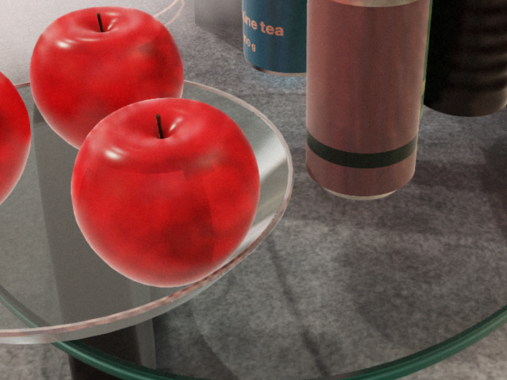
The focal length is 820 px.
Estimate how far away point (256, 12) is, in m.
0.512
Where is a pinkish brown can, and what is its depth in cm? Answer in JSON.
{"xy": [381, 21], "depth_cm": 35.8}
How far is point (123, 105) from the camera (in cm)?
39.4
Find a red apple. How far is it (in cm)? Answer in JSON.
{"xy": [175, 172], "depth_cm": 30.6}
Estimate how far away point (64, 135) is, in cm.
40.8
